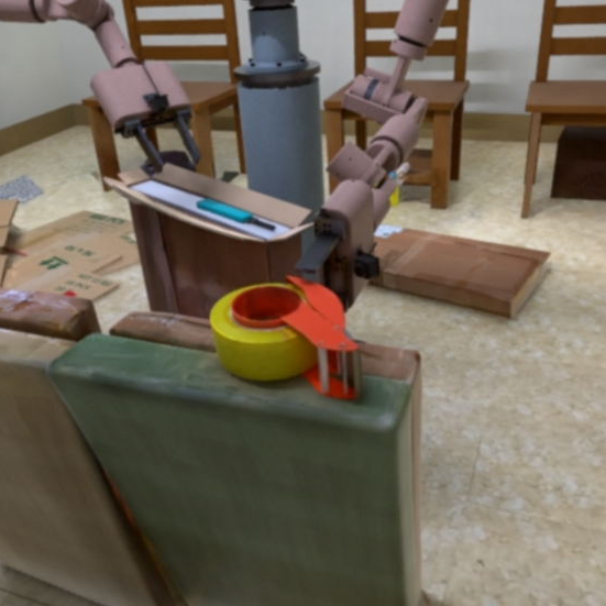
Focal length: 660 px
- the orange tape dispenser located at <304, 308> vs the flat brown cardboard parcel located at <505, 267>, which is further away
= flat brown cardboard parcel
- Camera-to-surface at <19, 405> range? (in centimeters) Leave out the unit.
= 85.1
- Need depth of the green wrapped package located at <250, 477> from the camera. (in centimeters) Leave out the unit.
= 79.6
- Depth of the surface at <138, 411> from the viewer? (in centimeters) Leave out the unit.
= 76.9
